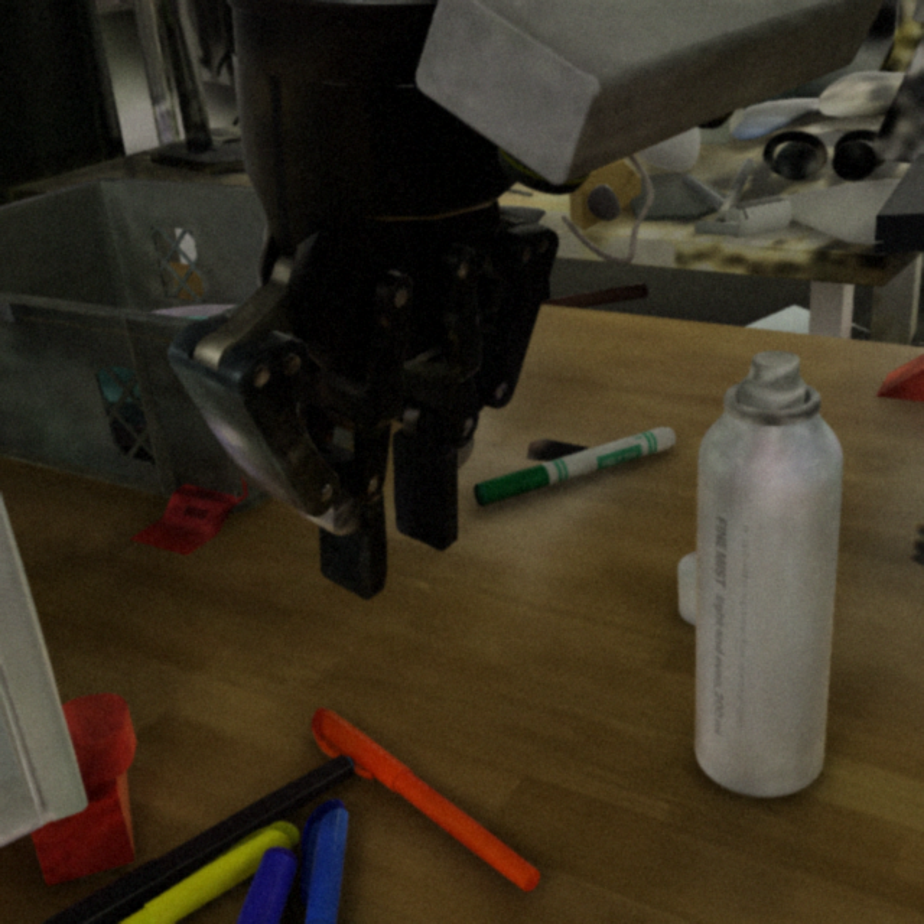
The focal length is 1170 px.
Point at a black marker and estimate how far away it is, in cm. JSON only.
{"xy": [338, 771], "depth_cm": 47.2}
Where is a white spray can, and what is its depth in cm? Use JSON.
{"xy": [776, 666], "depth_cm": 42.2}
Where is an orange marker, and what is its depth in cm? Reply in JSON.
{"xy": [404, 786], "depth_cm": 46.1}
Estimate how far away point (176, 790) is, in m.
0.48
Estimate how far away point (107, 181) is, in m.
1.04
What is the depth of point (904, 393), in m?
0.77
